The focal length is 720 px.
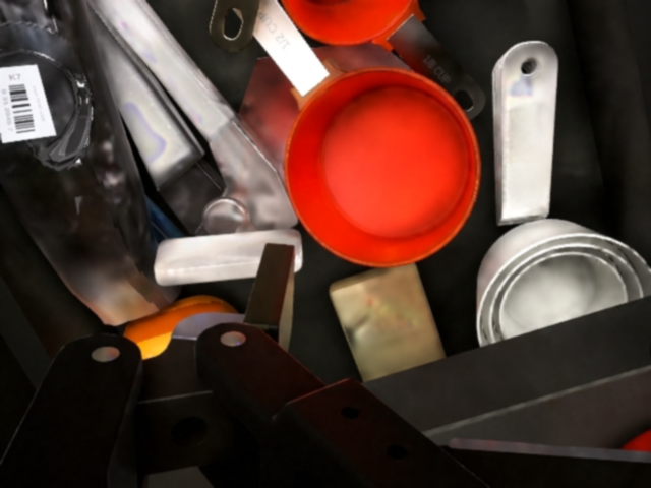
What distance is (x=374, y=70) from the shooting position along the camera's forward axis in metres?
0.274

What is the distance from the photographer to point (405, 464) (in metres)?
0.083

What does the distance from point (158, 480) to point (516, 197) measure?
0.641 feet

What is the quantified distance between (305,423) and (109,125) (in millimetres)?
233

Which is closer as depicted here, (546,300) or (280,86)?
(280,86)

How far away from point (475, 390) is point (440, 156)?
104 millimetres

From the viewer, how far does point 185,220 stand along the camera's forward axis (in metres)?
0.333

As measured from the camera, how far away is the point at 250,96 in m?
0.320

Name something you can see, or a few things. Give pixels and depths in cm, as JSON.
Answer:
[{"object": "white utensil", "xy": [219, 246], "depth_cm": 30.4}, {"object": "large red measuring cup", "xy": [249, 11], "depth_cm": 27.7}]

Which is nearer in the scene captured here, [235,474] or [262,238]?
[235,474]

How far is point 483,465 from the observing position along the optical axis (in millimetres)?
95

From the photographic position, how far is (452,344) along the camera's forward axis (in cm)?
37.6

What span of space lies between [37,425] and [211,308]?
24.2 cm

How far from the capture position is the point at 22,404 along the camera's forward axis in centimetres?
37.7

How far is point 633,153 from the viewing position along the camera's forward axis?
289 mm

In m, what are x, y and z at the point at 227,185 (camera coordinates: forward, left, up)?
(0.322, 0.044, 0.026)

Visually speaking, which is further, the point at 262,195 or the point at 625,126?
the point at 262,195

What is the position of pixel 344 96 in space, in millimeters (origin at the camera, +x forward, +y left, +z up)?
(300, -8, 62)
